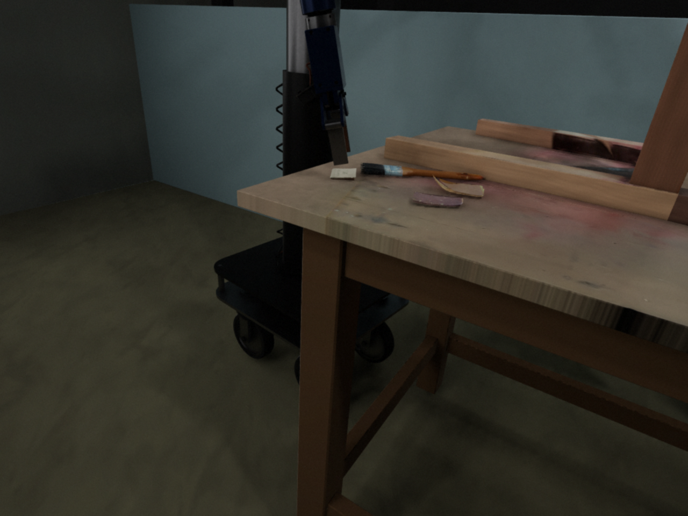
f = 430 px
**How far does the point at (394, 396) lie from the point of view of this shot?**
about 113.7 cm

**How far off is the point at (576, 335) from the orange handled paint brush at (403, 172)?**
about 36.4 cm

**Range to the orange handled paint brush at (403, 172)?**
about 70.8 cm

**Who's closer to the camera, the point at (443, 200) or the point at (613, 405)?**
the point at (443, 200)

